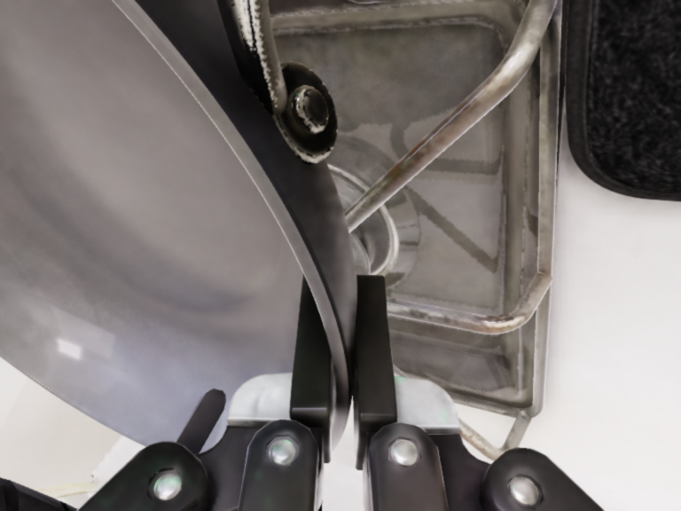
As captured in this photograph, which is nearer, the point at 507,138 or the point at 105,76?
the point at 105,76

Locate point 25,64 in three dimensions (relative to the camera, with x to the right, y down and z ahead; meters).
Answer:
(-0.094, -0.057, 0.159)

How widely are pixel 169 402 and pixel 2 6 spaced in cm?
14.7

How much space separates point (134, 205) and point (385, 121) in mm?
107

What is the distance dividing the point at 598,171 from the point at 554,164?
0.015 m

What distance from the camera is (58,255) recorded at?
226mm

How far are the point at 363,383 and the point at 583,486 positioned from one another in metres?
0.266

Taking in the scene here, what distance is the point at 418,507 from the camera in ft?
0.270

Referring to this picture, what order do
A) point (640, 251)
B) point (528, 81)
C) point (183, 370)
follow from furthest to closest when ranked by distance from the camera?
point (183, 370) > point (640, 251) > point (528, 81)

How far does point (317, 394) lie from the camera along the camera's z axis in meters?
0.099

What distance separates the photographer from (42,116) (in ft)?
0.567

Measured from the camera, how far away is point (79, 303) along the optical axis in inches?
9.07

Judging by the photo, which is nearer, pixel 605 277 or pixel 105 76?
pixel 105 76

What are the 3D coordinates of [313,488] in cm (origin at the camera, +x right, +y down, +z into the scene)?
(-0.4, 3.7, 8.4)

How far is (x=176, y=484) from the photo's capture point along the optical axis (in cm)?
8.4

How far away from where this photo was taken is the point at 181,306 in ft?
0.702

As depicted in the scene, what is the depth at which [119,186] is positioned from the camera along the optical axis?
7.04 inches
